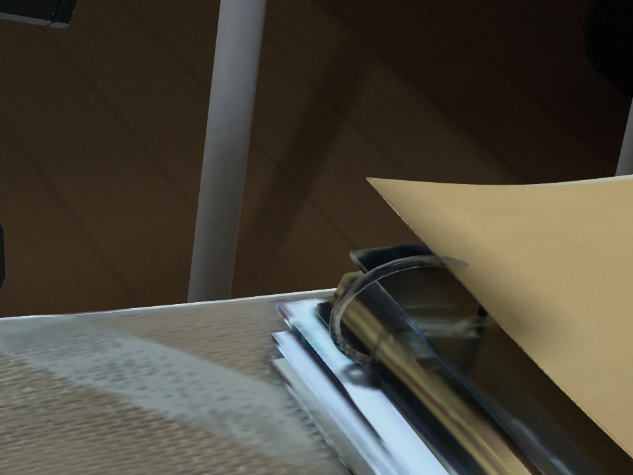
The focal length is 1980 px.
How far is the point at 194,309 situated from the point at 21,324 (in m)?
0.049

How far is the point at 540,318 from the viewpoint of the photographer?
490mm

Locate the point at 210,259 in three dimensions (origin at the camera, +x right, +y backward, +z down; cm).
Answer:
(-9.9, -184.0, 2.1)

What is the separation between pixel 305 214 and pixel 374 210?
3.25 inches

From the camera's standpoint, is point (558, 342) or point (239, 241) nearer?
point (558, 342)

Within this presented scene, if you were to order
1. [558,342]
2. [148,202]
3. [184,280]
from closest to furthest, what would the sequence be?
[558,342] < [184,280] < [148,202]

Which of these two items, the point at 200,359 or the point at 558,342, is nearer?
the point at 558,342

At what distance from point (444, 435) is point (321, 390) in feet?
0.130

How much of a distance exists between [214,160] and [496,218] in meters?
1.261

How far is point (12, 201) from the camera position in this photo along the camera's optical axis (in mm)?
2158

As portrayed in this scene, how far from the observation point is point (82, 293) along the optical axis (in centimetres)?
201.0

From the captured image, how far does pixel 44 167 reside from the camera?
2.235 meters

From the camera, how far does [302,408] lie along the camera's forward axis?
51.8cm

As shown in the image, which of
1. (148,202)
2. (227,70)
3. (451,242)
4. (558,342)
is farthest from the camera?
(148,202)

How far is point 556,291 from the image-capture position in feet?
1.659

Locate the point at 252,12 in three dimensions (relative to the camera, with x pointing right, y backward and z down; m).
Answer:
(-0.055, -1.721, -0.195)

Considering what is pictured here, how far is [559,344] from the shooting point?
479 mm

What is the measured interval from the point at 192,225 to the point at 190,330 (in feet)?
5.311

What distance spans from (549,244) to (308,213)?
5.543 feet

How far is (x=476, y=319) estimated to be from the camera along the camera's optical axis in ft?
1.712

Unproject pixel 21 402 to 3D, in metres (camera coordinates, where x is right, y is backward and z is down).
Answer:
(-0.076, -0.507, 0.042)

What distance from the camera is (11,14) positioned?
234 mm

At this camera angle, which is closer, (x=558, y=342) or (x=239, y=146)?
(x=558, y=342)
